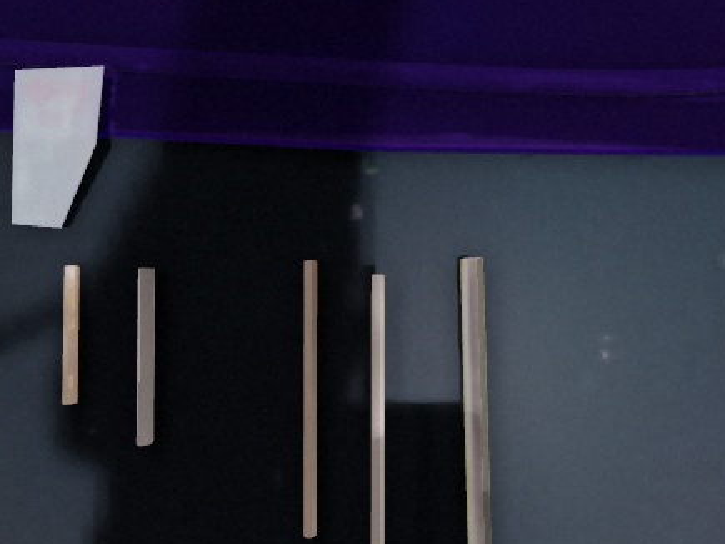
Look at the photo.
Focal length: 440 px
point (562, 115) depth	13.9 centimeters
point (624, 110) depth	13.7 centimeters
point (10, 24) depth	15.5 centimeters
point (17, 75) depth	14.7 centimeters
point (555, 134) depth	14.0 centimeters
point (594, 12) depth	13.8 centimeters
